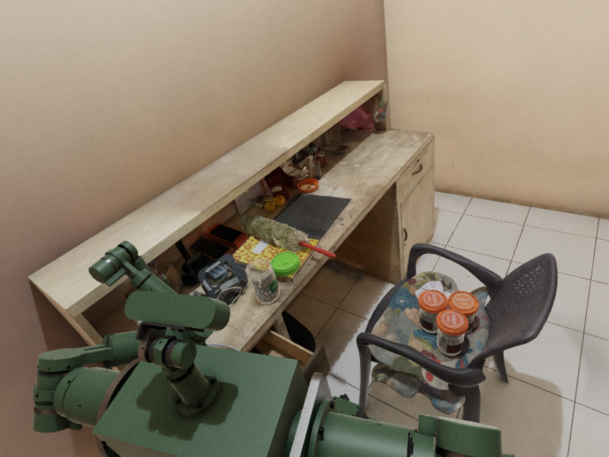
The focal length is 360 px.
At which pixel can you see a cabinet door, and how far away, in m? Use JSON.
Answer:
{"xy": [422, 229], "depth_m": 2.341}

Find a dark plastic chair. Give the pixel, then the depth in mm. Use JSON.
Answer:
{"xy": [501, 337], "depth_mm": 1107}

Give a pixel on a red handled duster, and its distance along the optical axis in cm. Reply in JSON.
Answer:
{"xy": [285, 234], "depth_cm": 141.9}

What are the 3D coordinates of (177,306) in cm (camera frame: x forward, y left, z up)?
(50.6, 18.1, -11.1)

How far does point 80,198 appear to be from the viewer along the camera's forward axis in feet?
3.989

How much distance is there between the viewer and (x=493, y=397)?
5.402 ft

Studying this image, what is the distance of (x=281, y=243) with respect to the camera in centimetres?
143.1

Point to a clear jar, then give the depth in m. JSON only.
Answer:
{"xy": [265, 285], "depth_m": 1.209}

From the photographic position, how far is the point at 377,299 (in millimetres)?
2237

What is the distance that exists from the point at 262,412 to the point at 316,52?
6.358 feet

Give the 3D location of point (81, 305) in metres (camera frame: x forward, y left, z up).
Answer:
(1.009, 0.631, -0.219)

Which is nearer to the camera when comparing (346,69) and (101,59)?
(101,59)

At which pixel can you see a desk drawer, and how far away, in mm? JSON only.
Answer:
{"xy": [424, 158], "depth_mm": 2087}

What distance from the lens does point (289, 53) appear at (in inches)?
72.09

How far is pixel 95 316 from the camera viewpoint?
135.1 cm

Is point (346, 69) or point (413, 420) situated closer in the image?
point (413, 420)

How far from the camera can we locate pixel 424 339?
141.2 cm

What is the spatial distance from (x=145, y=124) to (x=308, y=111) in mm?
892

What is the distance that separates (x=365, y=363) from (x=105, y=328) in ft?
3.303

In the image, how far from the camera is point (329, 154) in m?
2.146

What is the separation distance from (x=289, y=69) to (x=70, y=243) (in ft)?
4.274

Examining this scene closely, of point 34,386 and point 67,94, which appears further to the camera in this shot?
point 67,94
